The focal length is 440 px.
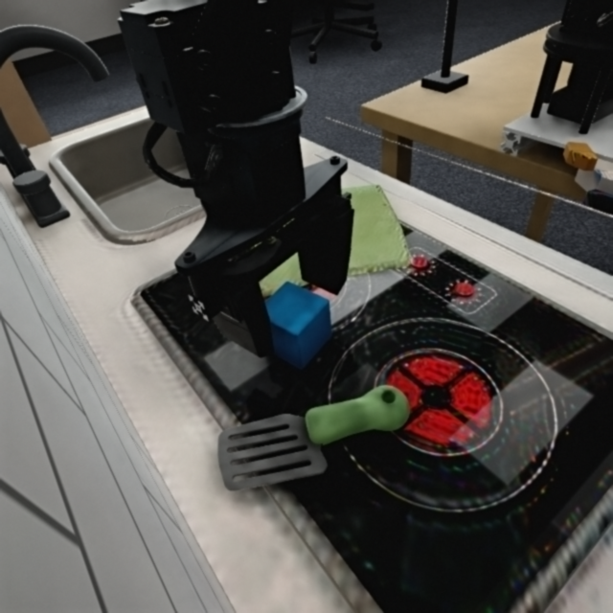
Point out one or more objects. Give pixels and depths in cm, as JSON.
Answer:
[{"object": "spatula", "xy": [382, 409], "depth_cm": 19.8}, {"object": "blue cube", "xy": [296, 309], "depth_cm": 23.0}]

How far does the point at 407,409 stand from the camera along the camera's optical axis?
20.1 centimetres

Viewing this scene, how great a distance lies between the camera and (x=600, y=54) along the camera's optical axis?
1.157ft

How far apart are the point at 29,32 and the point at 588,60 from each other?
0.451m

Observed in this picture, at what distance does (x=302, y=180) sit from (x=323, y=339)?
0.306ft

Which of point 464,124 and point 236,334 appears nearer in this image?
point 236,334

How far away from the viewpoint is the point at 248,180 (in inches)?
6.63

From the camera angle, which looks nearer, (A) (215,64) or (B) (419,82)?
(A) (215,64)

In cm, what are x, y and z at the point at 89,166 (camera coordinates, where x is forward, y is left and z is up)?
(51.8, 25.4, 16.5)

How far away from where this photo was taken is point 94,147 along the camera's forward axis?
0.516m

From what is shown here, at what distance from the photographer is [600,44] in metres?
0.356

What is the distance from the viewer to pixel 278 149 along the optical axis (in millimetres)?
169

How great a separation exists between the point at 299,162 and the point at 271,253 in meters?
0.039

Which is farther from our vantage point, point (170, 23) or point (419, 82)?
point (419, 82)

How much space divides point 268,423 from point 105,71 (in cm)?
36.6

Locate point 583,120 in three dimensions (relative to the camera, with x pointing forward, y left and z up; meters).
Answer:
(0.392, -0.246, 0.166)

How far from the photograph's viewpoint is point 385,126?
0.554m

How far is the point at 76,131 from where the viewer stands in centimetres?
55.0
